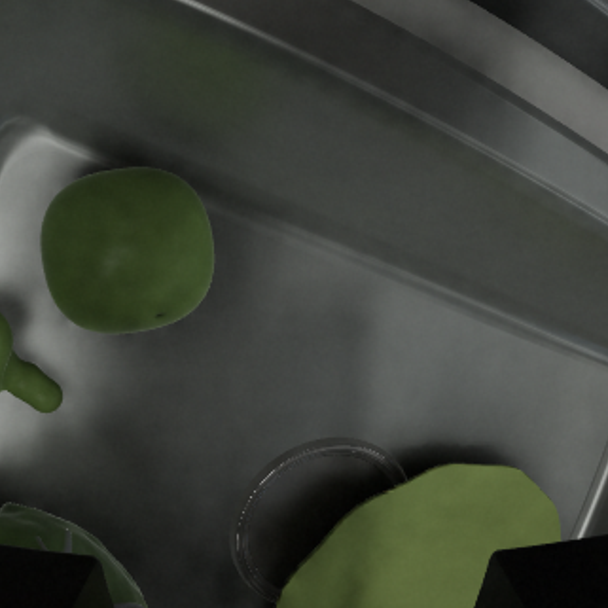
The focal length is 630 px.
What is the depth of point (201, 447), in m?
0.146
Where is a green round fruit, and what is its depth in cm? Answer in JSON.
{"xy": [107, 268], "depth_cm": 10.8}
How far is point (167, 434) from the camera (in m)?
0.143
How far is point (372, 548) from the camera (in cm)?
14.8
